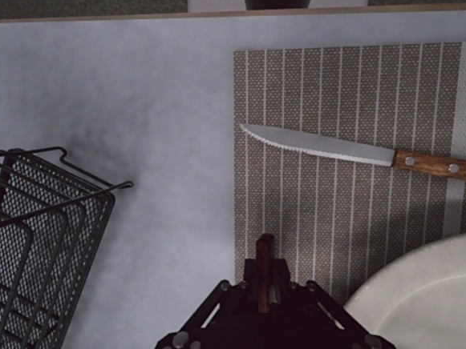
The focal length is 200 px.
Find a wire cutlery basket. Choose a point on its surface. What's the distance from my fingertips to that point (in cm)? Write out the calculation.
Where the fingertips would meet: at (264, 265), depth ≈ 14.4 cm
Wire cutlery basket: at (10, 220), depth ≈ 8.3 cm
Forward = object depth - fingertip depth = 8.3 - 14.4 = -6.1 cm
Right of the fingertips ≈ -10.9 cm
Down from the fingertips ≈ -5.1 cm
Distance = √(forward² + right² + down²) = √((-6.1)² + (-10.9)² + (-5.1)²) = 13.5 cm
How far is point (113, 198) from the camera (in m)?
0.13
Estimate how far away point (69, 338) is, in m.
0.18
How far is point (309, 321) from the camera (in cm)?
8.6
